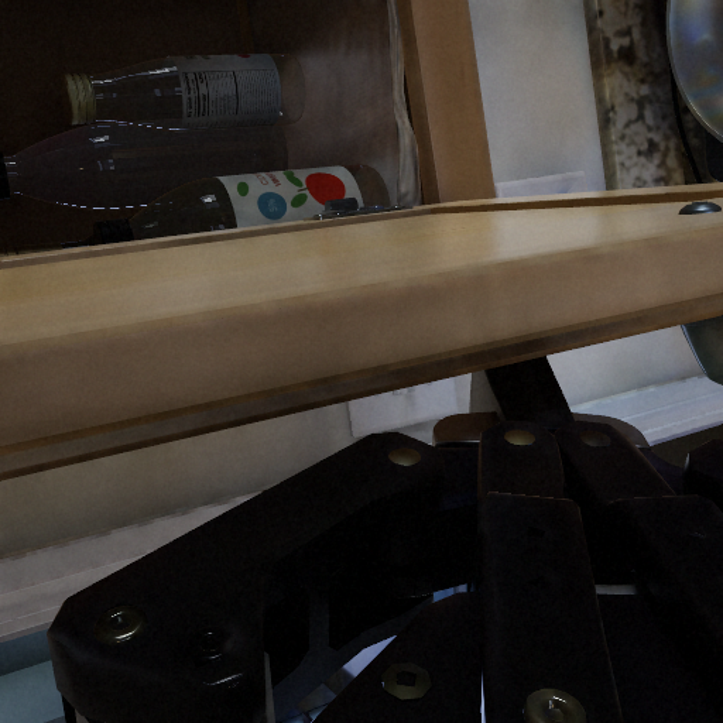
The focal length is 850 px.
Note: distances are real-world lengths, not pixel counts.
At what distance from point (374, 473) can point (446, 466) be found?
0.017m

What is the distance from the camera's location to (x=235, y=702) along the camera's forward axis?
8.2 centimetres

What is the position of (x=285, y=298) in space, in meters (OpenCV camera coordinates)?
(-0.010, -0.009, 0.116)

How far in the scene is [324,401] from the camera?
0.129 meters

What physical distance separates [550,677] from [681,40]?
0.875 m

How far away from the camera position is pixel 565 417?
0.139 meters

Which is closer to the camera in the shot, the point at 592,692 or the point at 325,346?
the point at 592,692

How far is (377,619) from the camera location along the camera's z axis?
0.123m

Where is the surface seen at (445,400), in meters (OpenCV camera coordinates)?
(0.087, 0.040, 0.873)

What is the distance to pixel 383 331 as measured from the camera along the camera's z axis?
12.3 cm

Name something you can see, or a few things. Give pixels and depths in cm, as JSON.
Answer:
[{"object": "wooden cupboard door", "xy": [106, 342], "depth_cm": 10.5}, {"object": "small clear bottle", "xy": [122, 100], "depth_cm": 59.7}]

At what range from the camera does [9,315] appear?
12.7 cm

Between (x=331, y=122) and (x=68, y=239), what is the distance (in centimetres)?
24.1

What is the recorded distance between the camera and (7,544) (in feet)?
2.286

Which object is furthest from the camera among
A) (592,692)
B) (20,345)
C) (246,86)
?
(246,86)

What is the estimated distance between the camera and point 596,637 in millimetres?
83

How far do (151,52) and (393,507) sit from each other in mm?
689

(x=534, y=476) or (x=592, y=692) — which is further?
(x=534, y=476)
